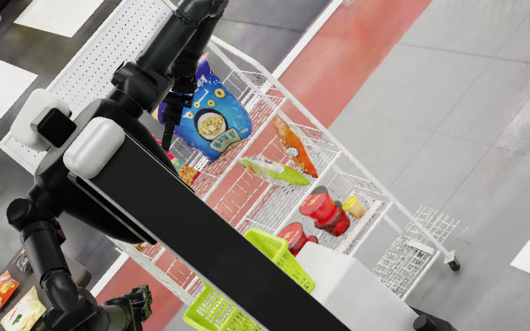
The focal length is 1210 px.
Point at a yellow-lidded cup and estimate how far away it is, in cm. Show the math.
Position in the image: (357, 209)
Edges: (346, 199), (362, 215)
Size in pixels = √((362 - 346)² + (215 - 199)²) = 23 px
True size ≈ 7.9 cm
Depth = focal length × true size / size in pixels = 1210 × 7.9 / 23 = 415.6 cm
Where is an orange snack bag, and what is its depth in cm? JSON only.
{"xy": [303, 160], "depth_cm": 389.5}
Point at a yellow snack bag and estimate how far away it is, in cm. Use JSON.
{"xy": [26, 315], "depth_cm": 450.1}
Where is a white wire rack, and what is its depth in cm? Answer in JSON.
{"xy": [455, 265], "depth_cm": 414.7}
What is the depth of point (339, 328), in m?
3.295
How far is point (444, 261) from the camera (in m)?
4.161
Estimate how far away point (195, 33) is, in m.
3.282
